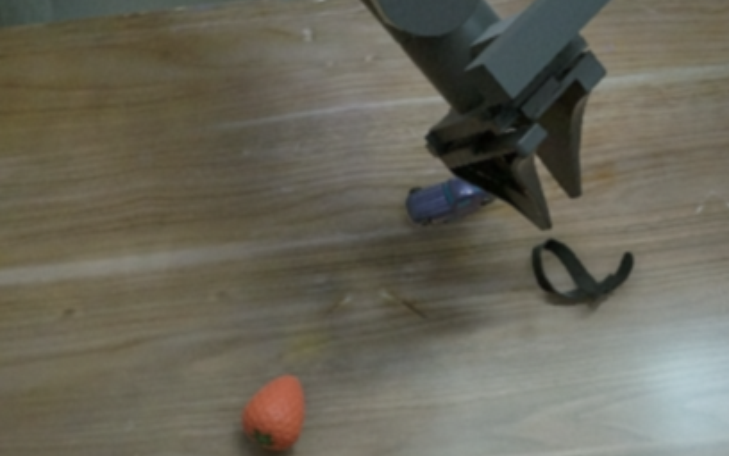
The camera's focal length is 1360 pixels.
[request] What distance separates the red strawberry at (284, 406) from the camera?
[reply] 92.0 centimeters.
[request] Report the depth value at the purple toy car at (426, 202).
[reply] Looks like 99.1 centimeters.
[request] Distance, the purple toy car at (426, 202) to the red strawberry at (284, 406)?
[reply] About 18.3 centimeters.
